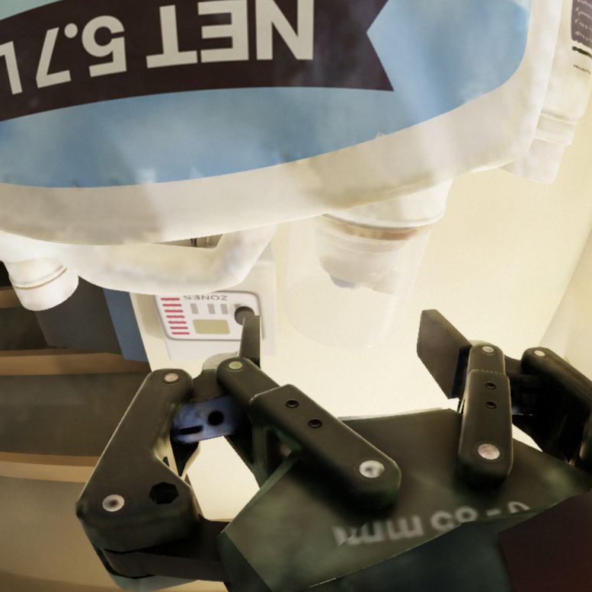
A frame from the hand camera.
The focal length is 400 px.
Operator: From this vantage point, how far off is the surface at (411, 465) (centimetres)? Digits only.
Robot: 7.8
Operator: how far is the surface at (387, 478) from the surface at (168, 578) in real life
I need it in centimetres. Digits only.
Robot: 5.2
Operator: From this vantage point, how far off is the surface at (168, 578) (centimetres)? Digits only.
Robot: 6.8
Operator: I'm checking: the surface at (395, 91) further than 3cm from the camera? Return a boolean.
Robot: true
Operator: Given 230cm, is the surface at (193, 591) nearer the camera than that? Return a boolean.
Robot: true
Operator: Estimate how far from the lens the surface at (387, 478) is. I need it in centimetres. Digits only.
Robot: 6.6
